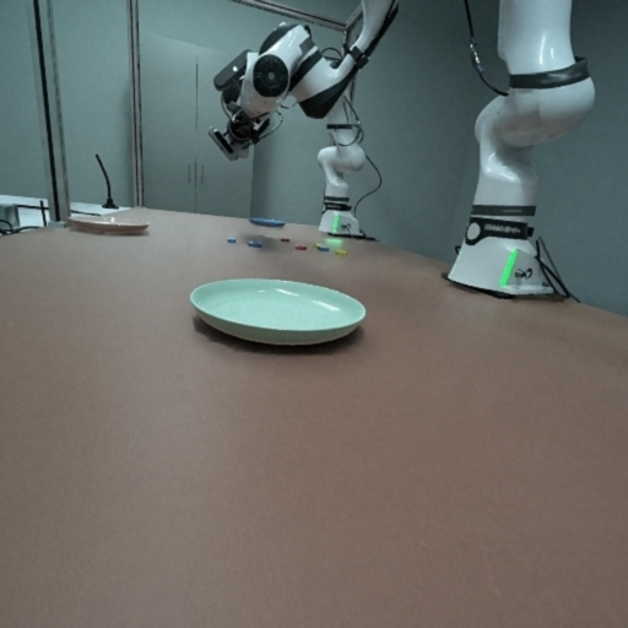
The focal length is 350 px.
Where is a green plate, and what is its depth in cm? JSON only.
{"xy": [252, 298], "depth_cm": 46.3}
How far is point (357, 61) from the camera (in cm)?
69.8
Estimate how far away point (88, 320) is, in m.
0.350
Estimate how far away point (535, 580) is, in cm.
14.4
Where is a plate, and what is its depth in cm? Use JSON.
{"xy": [112, 226], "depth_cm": 90.4}
